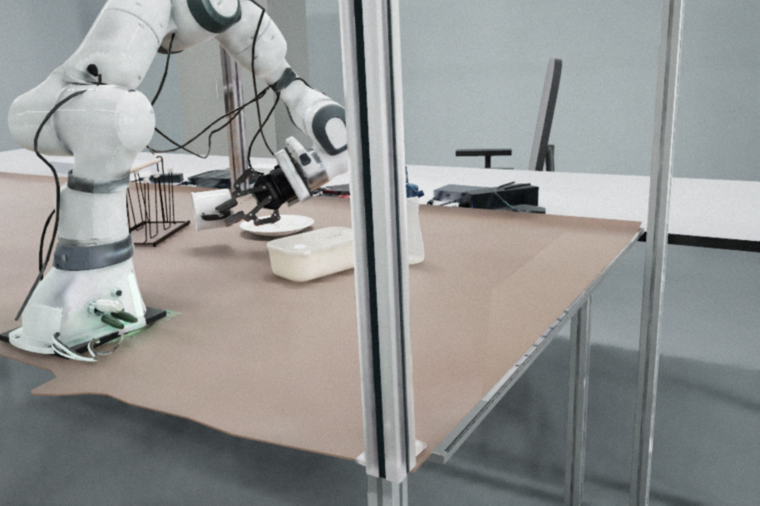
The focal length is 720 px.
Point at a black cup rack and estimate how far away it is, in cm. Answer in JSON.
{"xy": [155, 236], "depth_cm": 177.7}
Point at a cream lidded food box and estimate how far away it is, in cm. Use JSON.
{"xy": [319, 262], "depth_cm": 139.5}
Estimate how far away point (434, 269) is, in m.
1.43
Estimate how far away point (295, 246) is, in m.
1.40
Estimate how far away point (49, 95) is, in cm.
111.9
